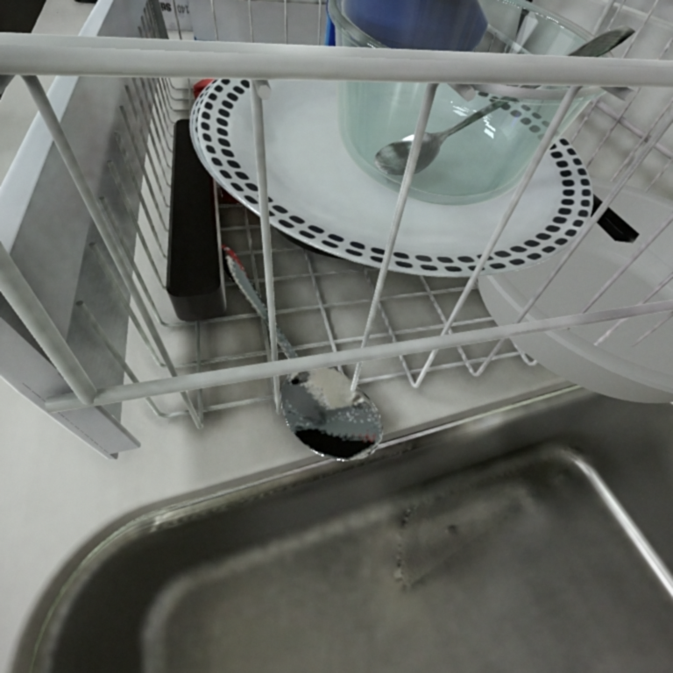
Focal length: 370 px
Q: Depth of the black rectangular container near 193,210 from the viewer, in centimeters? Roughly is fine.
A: 28
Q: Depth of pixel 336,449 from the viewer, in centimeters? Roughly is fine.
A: 18
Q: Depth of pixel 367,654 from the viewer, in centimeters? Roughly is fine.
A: 27
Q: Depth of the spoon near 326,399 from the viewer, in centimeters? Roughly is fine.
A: 22
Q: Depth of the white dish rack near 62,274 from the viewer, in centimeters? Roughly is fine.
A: 13
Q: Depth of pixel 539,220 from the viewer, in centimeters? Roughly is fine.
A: 23
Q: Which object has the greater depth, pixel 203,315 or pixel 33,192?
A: pixel 203,315
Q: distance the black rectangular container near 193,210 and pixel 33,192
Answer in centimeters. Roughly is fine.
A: 17
